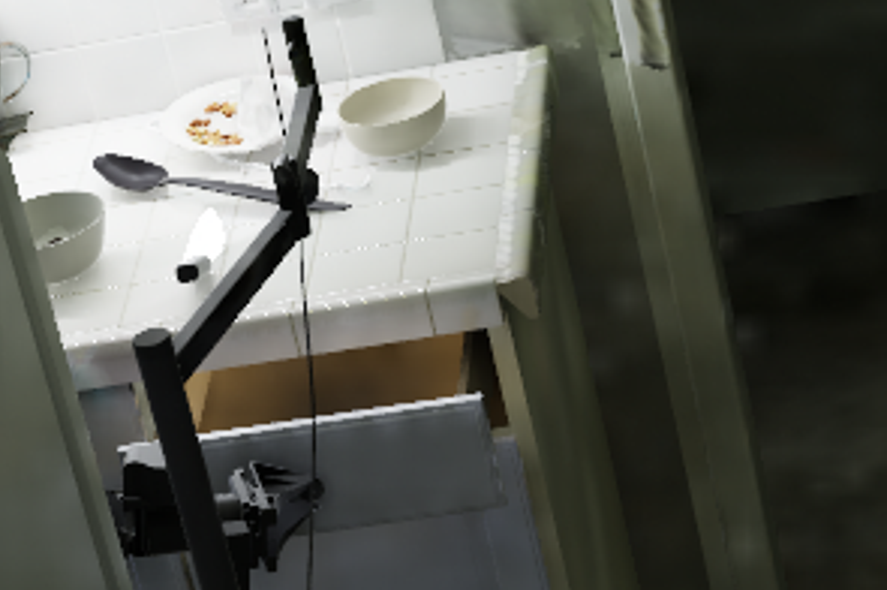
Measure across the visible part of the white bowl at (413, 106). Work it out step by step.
Real size ≈ 12.9 cm
Edges: (343, 130), (447, 104)
Apparent size = √((447 − 343)² + (130 − 104)²) = 107 px
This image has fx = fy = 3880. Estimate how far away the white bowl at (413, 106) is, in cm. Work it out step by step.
Depth = focal length × real size / apparent size = 3880 × 12.9 / 107 = 467.8 cm
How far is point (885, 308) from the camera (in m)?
5.980
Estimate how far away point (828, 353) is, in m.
5.899
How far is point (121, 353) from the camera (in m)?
4.417
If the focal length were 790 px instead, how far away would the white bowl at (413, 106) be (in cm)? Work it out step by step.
Depth = focal length × real size / apparent size = 790 × 12.9 / 107 = 95.2 cm
